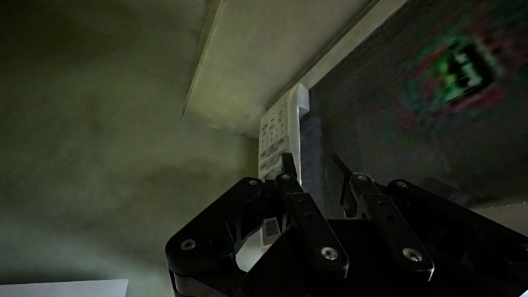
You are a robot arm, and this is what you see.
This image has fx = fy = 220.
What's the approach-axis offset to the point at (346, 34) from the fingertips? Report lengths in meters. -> 0.179m
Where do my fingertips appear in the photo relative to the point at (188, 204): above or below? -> Above
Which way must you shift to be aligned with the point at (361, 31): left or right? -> Right
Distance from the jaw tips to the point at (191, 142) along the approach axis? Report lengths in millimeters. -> 310mm
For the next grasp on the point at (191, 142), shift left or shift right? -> Left
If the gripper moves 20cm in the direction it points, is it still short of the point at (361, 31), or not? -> No
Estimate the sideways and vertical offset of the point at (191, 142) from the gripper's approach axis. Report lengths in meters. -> Left: 0.196m; down: 0.091m
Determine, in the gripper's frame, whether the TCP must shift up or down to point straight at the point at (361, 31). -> Up
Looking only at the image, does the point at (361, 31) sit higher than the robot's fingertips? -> Yes
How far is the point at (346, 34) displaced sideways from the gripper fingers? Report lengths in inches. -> Right: 3.0in
